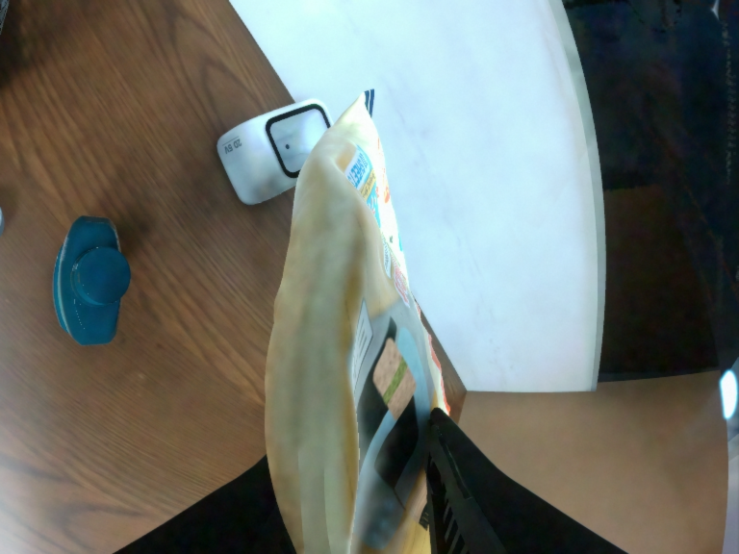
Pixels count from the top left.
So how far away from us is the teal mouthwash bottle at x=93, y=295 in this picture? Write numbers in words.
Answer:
Twelve centimetres.
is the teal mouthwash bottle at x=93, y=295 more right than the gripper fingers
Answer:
No.
